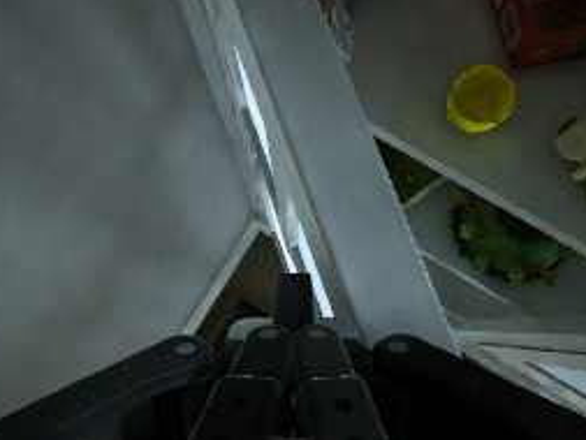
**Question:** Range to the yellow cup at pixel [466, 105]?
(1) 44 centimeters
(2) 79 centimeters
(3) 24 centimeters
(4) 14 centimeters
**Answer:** (1) 44 centimeters

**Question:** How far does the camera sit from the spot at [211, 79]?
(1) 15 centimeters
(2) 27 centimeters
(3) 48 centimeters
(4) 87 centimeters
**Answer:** (3) 48 centimeters

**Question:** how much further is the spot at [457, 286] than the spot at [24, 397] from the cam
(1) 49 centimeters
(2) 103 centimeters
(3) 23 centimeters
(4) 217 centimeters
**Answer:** (1) 49 centimeters

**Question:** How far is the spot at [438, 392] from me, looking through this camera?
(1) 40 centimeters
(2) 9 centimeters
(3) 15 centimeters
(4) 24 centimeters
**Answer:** (2) 9 centimeters

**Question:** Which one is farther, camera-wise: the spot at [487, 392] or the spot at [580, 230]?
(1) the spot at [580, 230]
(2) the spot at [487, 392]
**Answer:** (1) the spot at [580, 230]

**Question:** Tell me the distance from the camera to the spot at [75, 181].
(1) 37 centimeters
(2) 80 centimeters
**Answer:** (1) 37 centimeters

